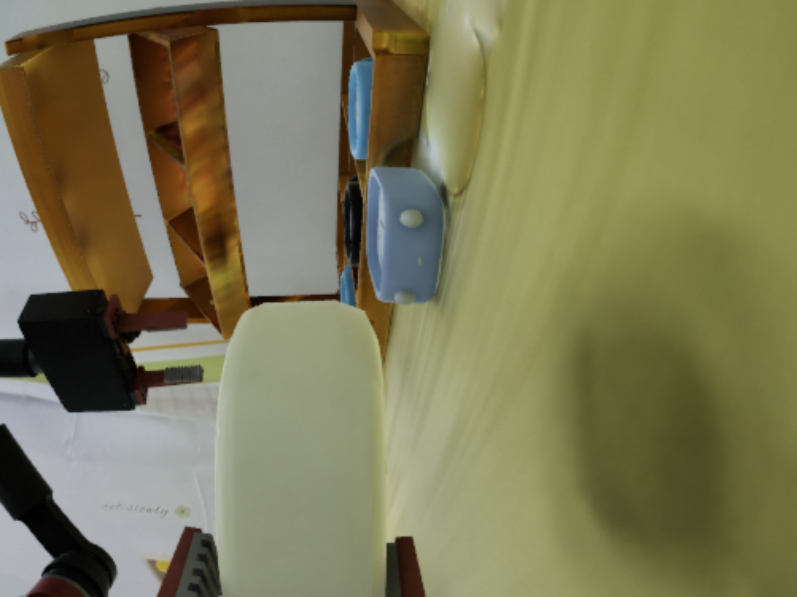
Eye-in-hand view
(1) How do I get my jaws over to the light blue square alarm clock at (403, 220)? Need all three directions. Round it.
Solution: Right 5 centimeters, up 2 centimeters, forward 21 centimeters
